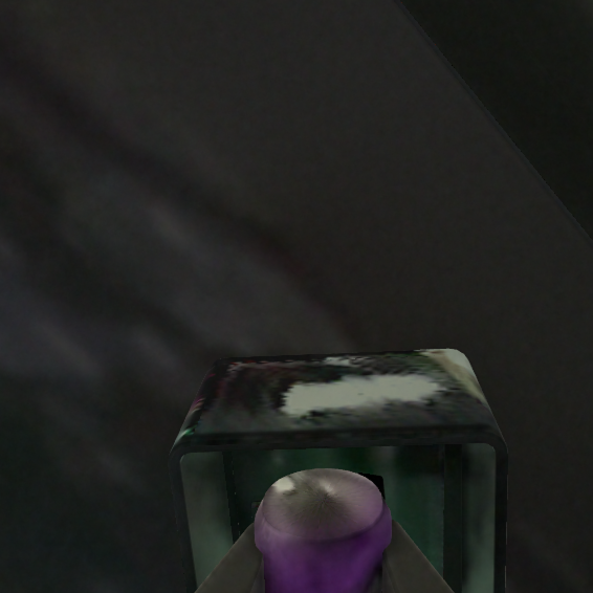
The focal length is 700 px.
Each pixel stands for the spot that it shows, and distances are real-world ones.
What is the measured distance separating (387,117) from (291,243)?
28 mm

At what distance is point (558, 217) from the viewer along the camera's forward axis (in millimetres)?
128

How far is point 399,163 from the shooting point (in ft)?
0.416

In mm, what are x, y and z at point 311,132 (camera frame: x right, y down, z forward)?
(3, -29, 126)

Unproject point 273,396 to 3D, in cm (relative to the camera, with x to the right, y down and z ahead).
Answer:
(-0.4, 1.7, 11.7)

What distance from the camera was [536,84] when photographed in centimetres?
12.4

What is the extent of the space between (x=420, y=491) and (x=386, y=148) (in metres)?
0.065

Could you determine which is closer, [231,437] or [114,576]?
[231,437]

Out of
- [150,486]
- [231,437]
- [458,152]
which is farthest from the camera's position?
[150,486]

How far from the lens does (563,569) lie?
5.91 inches

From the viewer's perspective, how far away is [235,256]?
0.436ft

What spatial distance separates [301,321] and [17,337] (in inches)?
2.20

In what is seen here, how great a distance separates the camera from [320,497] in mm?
99

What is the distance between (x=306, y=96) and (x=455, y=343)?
5.4cm

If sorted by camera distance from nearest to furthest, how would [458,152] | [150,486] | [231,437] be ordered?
[231,437] < [458,152] < [150,486]

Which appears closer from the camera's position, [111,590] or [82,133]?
[82,133]

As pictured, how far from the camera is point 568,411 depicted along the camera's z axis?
0.139m

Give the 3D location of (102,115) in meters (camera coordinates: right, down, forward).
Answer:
(-0.035, -0.032, 0.126)

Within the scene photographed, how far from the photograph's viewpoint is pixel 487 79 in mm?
122

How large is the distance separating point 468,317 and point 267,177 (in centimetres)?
4.7

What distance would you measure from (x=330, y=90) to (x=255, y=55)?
1.4 centimetres

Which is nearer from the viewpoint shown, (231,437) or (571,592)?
(231,437)

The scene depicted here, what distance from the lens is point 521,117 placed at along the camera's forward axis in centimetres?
12.4
